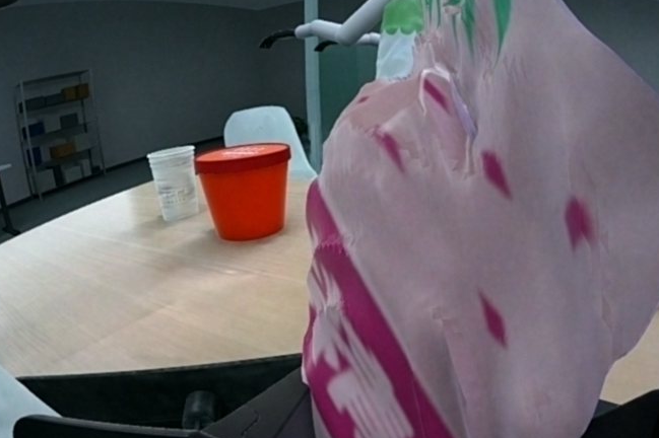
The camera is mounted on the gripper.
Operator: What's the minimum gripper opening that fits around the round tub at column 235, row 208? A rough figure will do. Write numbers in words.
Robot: Nine centimetres
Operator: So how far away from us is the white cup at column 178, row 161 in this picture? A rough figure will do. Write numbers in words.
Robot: Fifty-one centimetres
